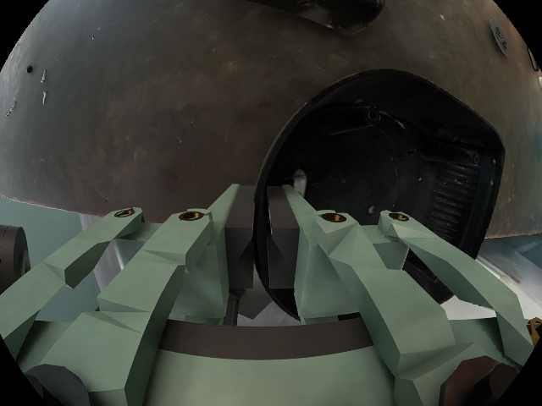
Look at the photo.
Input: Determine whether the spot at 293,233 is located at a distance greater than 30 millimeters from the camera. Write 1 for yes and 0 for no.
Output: 1
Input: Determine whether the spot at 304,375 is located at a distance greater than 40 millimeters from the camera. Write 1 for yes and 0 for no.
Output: 0
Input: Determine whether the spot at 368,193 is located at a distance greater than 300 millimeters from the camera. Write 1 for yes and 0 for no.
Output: 0
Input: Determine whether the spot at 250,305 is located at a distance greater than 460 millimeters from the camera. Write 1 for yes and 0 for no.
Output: 1
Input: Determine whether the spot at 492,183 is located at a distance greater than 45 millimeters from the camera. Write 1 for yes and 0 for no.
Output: 1
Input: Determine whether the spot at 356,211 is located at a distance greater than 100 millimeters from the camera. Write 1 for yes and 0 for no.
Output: 1
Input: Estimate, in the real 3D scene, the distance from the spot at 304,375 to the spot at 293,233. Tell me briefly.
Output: About 41 millimeters.
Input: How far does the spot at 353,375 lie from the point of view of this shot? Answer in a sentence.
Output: Its depth is about 15 millimeters.
